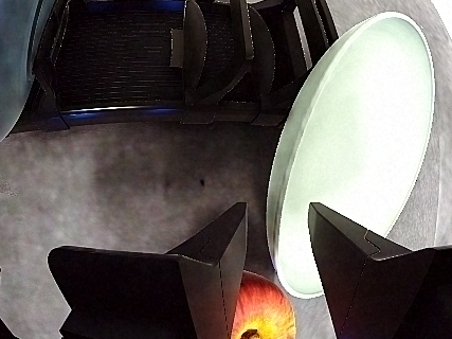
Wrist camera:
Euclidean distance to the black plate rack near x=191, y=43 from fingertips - 5.5 inches
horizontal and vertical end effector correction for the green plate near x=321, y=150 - right: 1.0 inches, up: 0.7 inches
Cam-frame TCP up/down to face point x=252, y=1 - up
